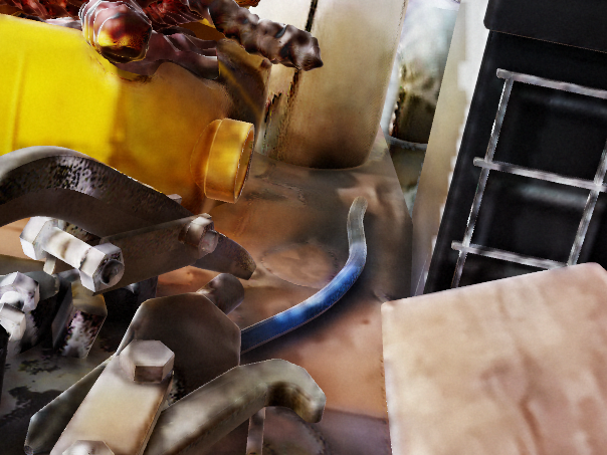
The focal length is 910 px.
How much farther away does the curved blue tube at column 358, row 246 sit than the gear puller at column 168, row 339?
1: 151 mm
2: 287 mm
1: 151 mm
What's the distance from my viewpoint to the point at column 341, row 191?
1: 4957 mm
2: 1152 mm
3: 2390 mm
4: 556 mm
4: 556 mm
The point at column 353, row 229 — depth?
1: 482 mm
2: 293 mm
1: 482 mm
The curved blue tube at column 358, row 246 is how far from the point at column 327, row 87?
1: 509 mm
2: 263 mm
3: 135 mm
3: 135 mm
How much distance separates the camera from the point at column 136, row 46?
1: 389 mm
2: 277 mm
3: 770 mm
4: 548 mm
1: 389 mm
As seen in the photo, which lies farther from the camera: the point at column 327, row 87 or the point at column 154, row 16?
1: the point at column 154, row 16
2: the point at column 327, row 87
2: the point at column 327, row 87
